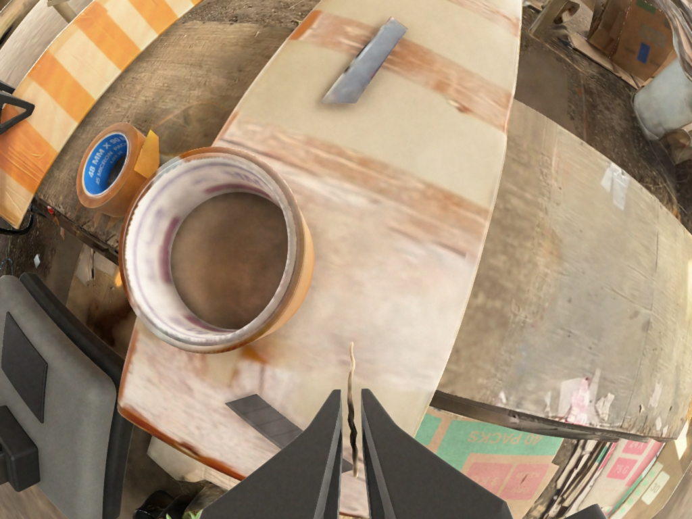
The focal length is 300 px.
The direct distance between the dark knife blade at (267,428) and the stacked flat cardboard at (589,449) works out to 834 millimeters.
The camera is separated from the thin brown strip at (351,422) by 98 millimeters.
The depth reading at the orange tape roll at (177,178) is 121 millimeters.
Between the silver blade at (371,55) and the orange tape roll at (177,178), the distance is 146 millimeters.
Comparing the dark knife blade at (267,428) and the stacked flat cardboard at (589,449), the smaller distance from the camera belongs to the dark knife blade.
